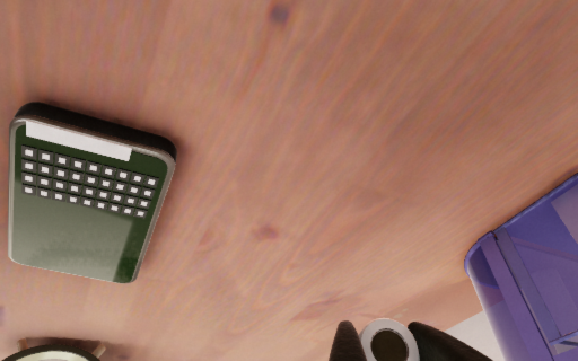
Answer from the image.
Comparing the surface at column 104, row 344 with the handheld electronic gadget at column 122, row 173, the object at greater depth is the surface at column 104, row 344.
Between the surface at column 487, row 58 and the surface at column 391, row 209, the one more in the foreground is the surface at column 487, row 58.
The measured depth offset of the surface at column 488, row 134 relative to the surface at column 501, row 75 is 2.2 centimeters.
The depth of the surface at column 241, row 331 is 29.9 centimeters.
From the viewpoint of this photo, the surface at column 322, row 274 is 24.1 centimeters away.
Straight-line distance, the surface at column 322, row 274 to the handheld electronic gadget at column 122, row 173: 13.9 centimeters.
